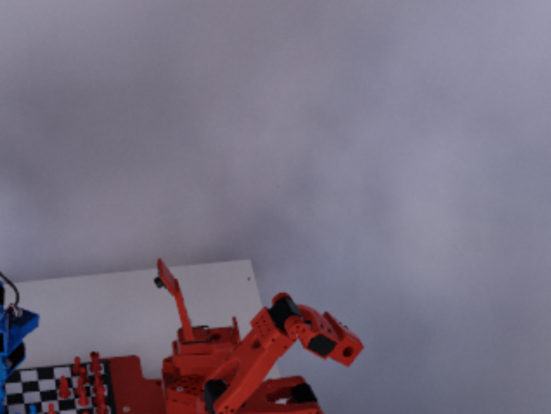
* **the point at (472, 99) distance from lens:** 4.70m.
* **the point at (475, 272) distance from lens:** 4.88m.
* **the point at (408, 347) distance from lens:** 4.95m.
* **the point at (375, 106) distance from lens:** 4.69m.
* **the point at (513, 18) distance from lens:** 4.63m.
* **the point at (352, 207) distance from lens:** 4.78m.
